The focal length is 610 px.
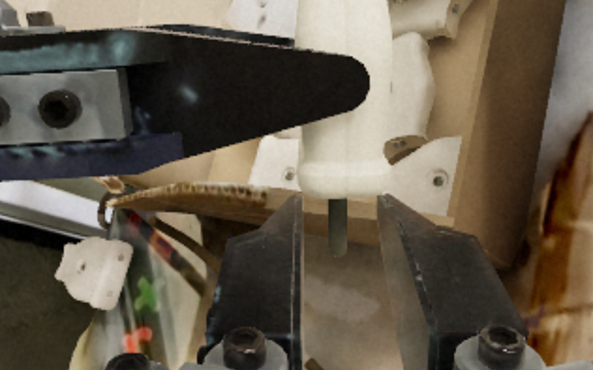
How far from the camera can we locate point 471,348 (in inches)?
2.90

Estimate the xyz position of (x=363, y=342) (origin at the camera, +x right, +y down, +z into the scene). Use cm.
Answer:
(2.6, 6.1, 24.1)

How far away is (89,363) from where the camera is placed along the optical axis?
0.326 m

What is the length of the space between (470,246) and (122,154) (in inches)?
2.18

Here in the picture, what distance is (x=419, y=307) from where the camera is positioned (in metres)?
0.086

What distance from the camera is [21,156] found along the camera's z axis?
0.086m

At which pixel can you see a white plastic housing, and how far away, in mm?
[344, 4], 94 mm

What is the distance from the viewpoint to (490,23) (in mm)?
181

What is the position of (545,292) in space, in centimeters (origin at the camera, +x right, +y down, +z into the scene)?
(8.3, 3.6, 20.9)

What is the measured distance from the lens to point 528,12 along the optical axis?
203 millimetres

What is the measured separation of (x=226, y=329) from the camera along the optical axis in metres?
0.080

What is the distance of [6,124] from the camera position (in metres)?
0.084
